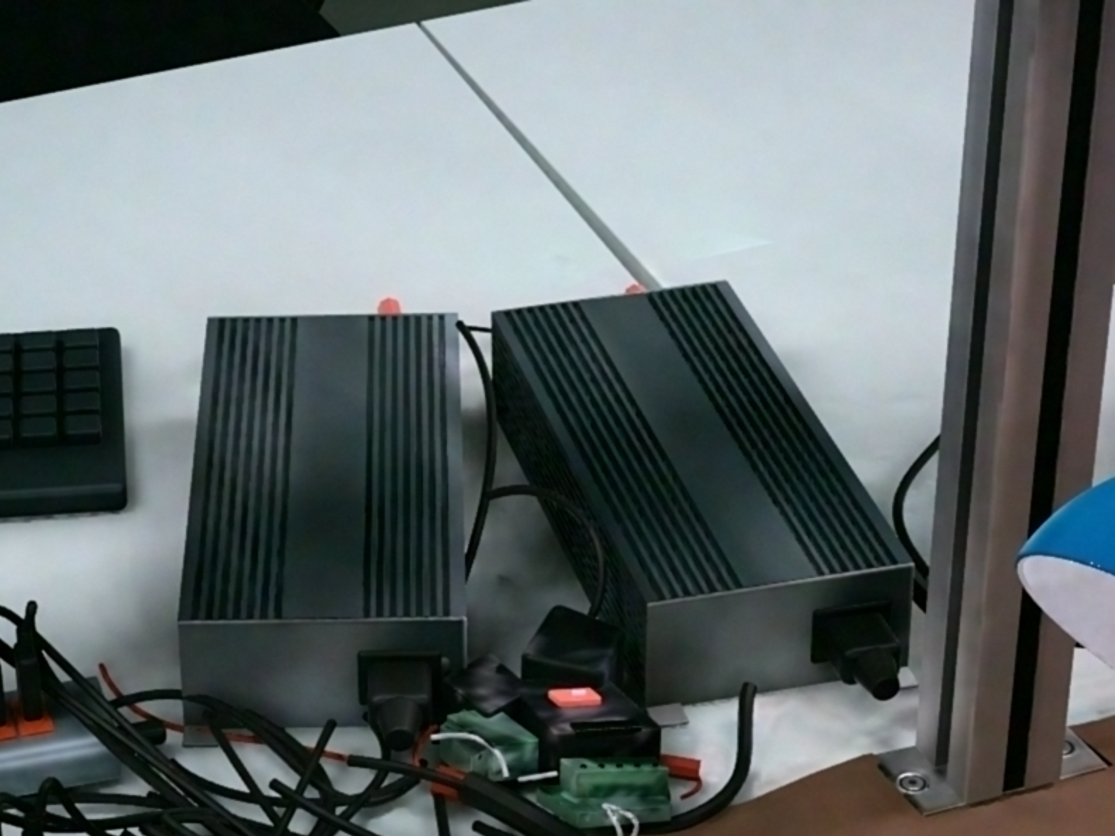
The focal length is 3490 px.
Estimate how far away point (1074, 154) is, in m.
1.142
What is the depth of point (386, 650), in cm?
132.4
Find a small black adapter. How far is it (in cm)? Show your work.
Location: (577, 709)
Edge pixels: (440, 732), (641, 710)
Apparent size = sqrt((641 - 440)^2 + (732 - 710)^2) = 202 px
True size: about 7.6 cm
Depth = focal length * true size / apparent size = 3490 * 7.6 / 202 = 131.3 cm
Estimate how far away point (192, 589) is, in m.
1.336
